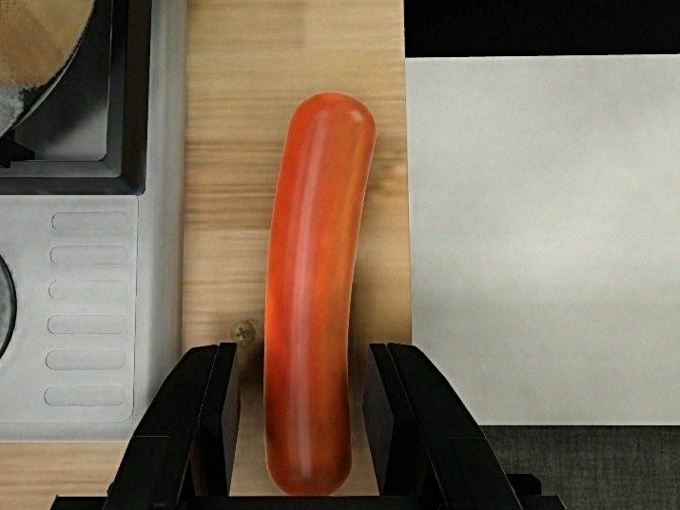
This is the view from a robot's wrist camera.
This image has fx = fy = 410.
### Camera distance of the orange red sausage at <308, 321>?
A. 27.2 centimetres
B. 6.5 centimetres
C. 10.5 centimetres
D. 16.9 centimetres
C.

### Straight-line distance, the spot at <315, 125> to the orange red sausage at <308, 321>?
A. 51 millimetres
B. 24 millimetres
A.

